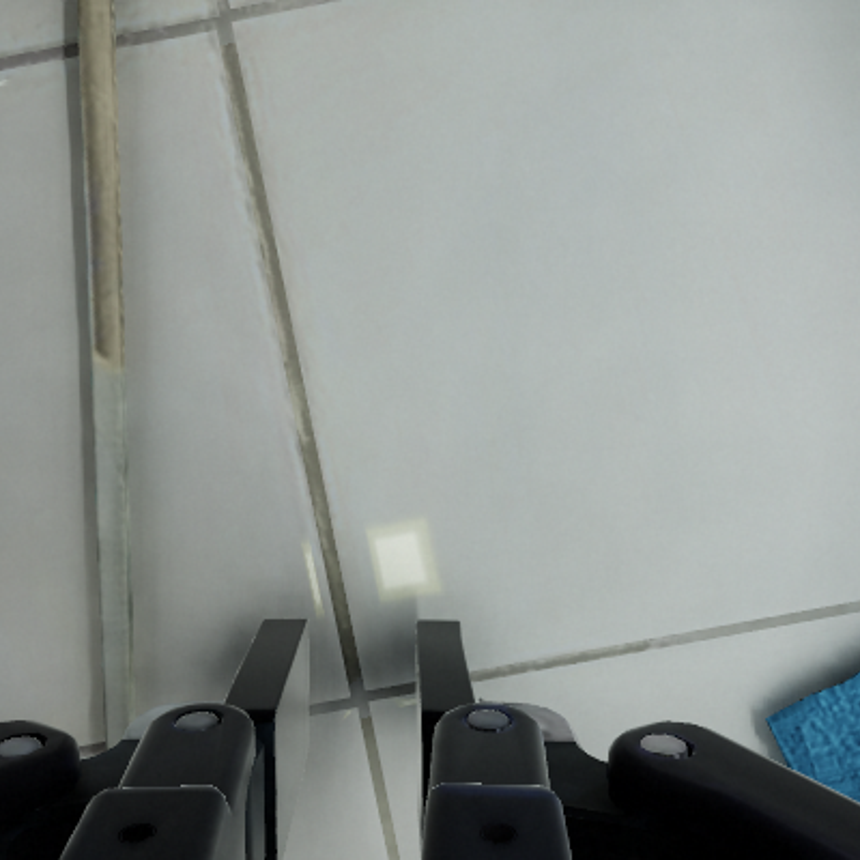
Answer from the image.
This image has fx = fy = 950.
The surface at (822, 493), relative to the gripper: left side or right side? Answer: right
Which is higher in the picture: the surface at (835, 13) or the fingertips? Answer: the surface at (835, 13)
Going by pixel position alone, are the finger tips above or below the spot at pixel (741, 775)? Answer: above
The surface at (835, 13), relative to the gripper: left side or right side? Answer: right
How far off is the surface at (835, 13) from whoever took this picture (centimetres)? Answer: 15
